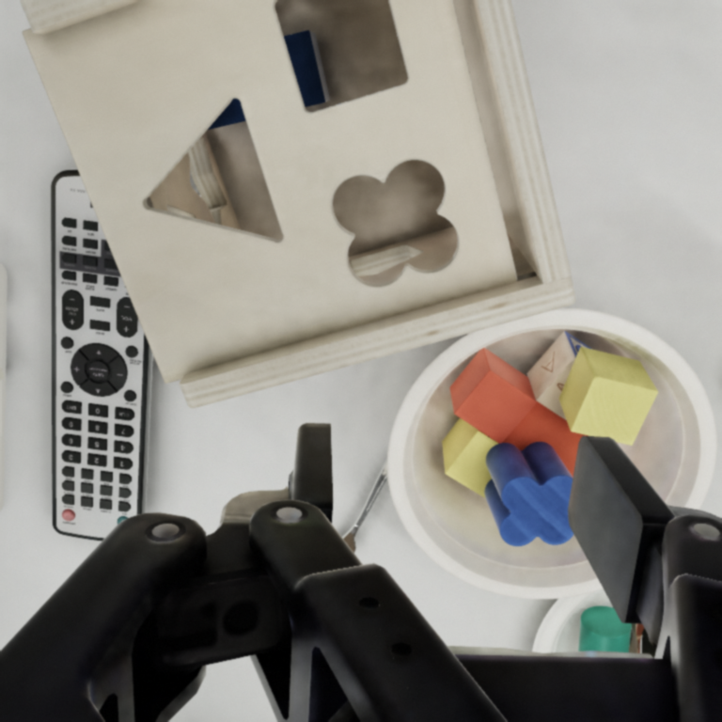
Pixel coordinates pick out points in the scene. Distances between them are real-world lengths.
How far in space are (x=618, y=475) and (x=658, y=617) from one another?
28mm

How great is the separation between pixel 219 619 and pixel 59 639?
29 millimetres

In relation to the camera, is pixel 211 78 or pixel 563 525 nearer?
pixel 211 78

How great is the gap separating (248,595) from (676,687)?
5.9cm

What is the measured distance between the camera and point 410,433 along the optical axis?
373 mm

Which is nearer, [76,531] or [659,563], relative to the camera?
[659,563]

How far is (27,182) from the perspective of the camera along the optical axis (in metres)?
0.39

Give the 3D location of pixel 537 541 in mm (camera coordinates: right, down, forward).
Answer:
(95, 97, 423)

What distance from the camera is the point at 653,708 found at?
0.09 metres

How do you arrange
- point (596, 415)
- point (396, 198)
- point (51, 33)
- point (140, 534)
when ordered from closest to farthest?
point (140, 534), point (51, 33), point (596, 415), point (396, 198)

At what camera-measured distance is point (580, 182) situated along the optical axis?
385 mm

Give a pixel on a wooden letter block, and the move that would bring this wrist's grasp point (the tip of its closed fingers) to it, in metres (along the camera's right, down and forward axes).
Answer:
(541, 381), offset (0.071, -0.012, 0.216)

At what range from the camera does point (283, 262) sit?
26.9 cm

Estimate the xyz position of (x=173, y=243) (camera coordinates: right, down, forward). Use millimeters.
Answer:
(-64, -40, 268)

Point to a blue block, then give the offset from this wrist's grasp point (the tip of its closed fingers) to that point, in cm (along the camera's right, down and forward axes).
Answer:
(526, 477), offset (5.6, 3.1, 18.1)

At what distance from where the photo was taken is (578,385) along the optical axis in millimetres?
359

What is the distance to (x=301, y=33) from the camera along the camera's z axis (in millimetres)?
325

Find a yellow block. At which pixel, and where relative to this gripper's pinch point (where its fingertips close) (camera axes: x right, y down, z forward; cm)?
(459, 447), offset (3.1, 2.2, 22.4)

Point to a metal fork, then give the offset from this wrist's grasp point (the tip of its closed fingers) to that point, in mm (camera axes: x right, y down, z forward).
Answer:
(377, 489), offset (-10, 50, 264)

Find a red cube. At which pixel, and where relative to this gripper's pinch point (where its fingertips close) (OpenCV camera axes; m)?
(489,397), offset (0.043, -0.004, 0.209)

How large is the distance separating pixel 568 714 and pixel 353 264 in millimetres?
305

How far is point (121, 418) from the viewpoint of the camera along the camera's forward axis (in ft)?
1.35
